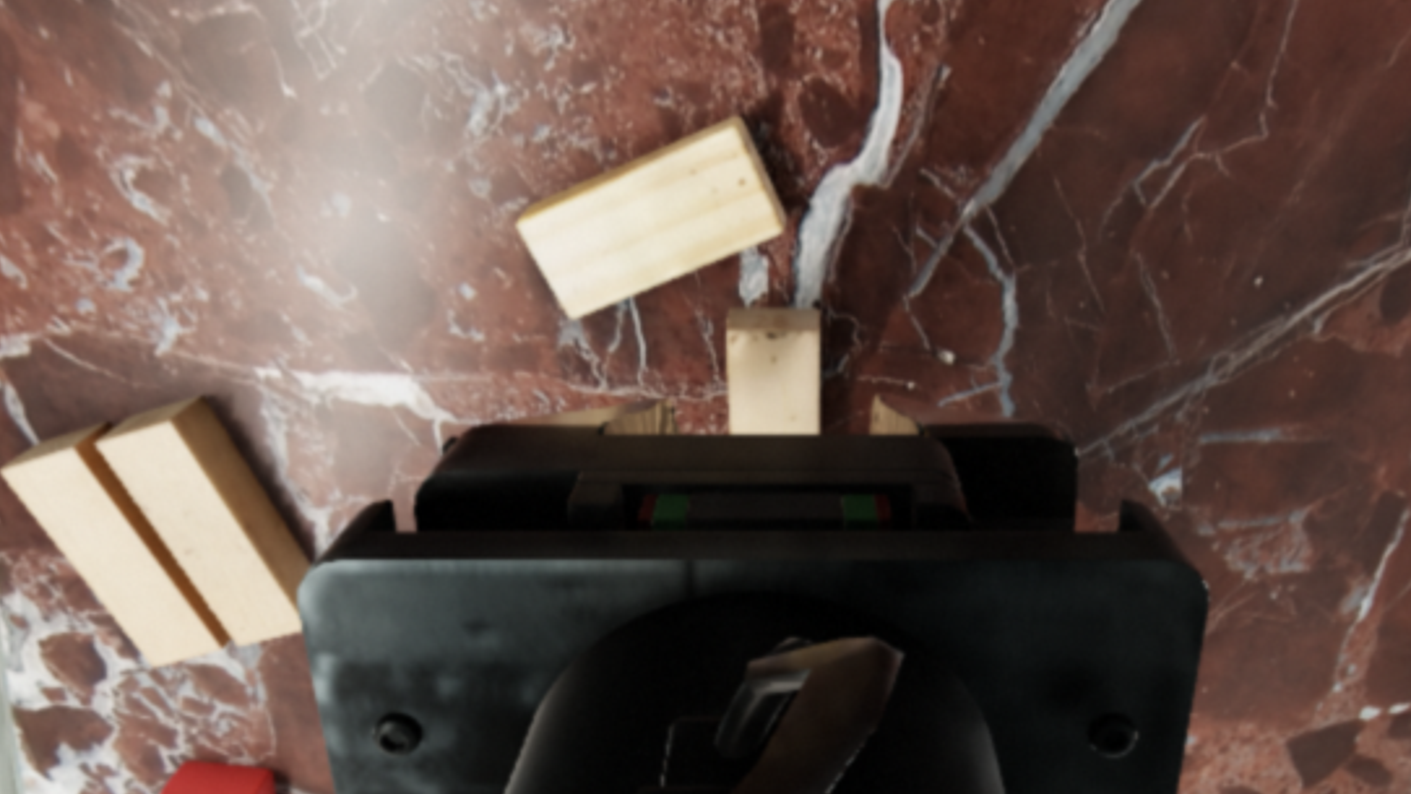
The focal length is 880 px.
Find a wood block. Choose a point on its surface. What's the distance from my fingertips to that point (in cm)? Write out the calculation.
Where the fingertips would meet: at (772, 427), depth ≈ 20.3 cm
Wood block: at (774, 363), depth ≈ 22.8 cm
Ahead = object depth - fingertip depth = 22.8 - 20.3 = 2.5 cm
Right of the fingertips ≈ 0.0 cm
Down from the fingertips ≈ -1.2 cm
Total distance = sqrt(ahead^2 + right^2 + down^2) = sqrt(2.5^2 + 0.0^2 + (-1.2)^2) = 2.8 cm
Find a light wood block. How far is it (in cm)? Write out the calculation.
Position in the image: (587, 266)
Opposite edges: (541, 269), (764, 172)
Size in pixels = sqrt((764 - 541)^2 + (269 - 172)^2) = 243 px
True size ≈ 6.0 cm
Distance from the camera = focal length * true size / size in pixels = 880 * 6.0 / 243 = 21.7 cm
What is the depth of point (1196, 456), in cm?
25.5
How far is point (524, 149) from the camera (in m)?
0.222
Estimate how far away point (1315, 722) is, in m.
0.294
